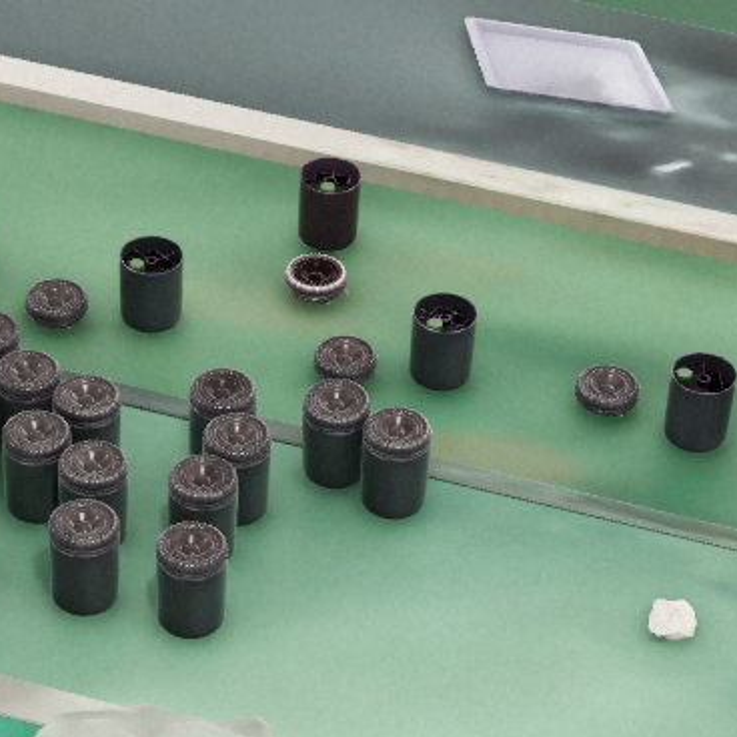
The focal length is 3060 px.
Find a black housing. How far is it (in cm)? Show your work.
Pixel: (145, 277)
Edge pixels: (151, 236), (151, 331)
Size in pixels = 331 − 236 = 95 px
Actual size ≈ 9.3 cm
Depth = focal length × actual size ÷ size in pixels = 3060 × 9.3 ÷ 95 = 299.6 cm
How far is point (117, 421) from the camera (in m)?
2.76
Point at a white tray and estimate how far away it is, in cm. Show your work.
Pixel: (569, 59)
Edge pixels: (476, 53), (658, 80)
Size in pixels = √((658 − 476)² + (80 − 53)²) = 184 px
Actual size ≈ 19.6 cm
Depth = focal length × actual size ÷ size in pixels = 3060 × 19.6 ÷ 184 = 326.0 cm
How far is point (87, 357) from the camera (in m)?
2.93
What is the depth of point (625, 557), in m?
2.75
